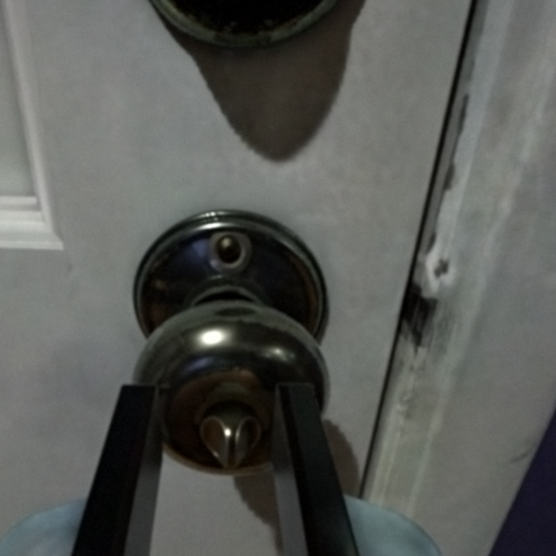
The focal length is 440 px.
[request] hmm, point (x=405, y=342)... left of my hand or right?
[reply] For point (x=405, y=342), it's right.
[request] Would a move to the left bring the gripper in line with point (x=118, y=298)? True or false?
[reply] true
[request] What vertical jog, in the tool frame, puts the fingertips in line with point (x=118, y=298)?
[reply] Move 0.011 m down.
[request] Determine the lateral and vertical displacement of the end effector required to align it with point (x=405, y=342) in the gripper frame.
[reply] It's 0.071 m right and 0.026 m down in the gripper's frame.
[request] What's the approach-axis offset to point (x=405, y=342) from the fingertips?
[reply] Approx. 0.066 m.
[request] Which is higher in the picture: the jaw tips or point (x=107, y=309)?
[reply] In the picture, point (x=107, y=309) appears higher than the jaw tips.
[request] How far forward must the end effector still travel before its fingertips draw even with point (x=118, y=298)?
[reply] Still 0.071 m.
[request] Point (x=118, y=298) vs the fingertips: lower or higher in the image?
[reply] In the image, point (x=118, y=298) appears higher than the fingertips.
